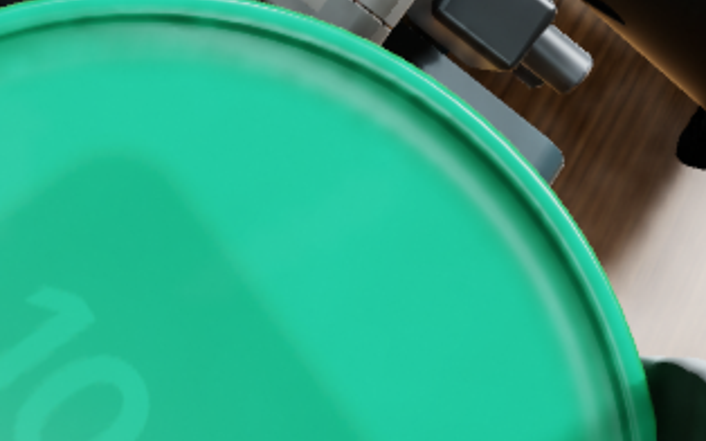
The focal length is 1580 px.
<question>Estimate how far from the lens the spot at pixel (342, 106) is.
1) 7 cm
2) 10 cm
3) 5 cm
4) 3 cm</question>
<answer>2</answer>
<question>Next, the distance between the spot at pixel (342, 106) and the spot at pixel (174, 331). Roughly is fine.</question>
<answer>2 cm</answer>
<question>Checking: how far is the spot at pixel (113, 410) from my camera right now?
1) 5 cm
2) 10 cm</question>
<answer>2</answer>
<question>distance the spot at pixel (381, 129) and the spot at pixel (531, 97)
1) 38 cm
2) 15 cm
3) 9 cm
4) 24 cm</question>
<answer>4</answer>
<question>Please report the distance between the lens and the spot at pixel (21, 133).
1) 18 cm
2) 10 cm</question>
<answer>2</answer>
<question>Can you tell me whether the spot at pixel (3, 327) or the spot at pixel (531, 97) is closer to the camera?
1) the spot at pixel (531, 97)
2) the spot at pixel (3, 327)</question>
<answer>2</answer>
